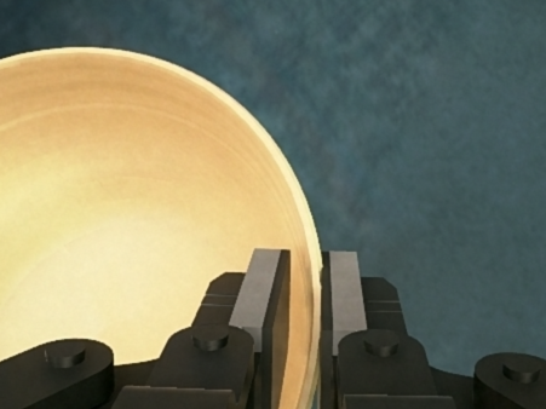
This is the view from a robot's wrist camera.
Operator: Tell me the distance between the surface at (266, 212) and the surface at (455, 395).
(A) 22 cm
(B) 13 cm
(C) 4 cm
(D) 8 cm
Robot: D
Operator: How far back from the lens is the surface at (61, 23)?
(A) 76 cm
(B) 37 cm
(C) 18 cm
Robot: B
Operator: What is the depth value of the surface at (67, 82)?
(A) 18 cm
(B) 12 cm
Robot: A
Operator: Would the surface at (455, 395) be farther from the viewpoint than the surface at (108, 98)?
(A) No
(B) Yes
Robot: A
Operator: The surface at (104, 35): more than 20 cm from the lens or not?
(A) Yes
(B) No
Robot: A
